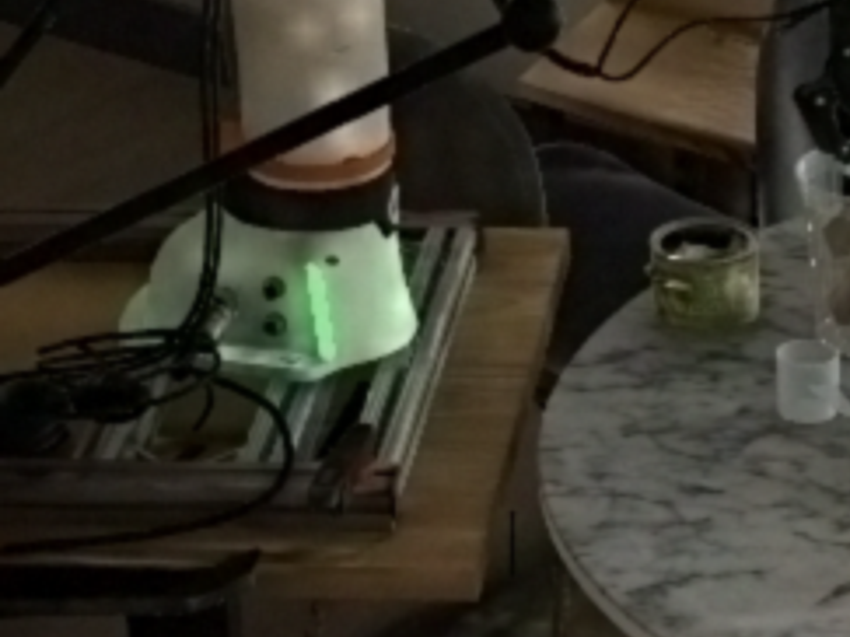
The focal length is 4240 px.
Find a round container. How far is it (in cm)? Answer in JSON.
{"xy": [701, 309], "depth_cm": 326.3}
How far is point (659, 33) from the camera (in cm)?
507.4
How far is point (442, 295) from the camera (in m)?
3.312
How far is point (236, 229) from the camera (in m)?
3.164
